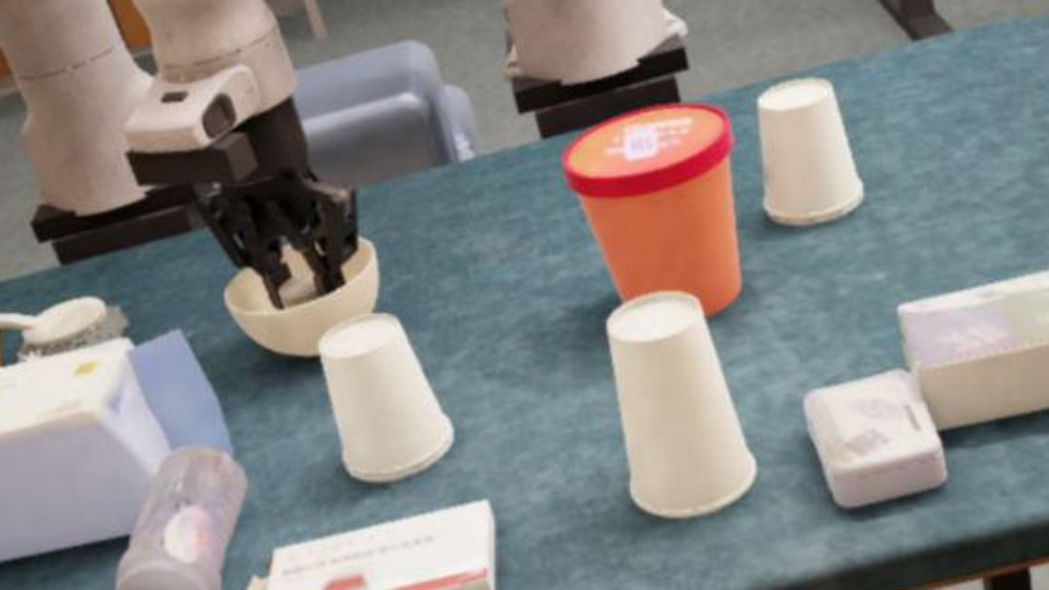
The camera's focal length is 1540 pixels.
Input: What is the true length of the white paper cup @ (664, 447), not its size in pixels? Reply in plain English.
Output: 12.9 cm.
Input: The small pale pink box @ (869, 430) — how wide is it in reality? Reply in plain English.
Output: About 6.4 cm, judging by the image.
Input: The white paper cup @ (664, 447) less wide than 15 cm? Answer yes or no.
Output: Yes.
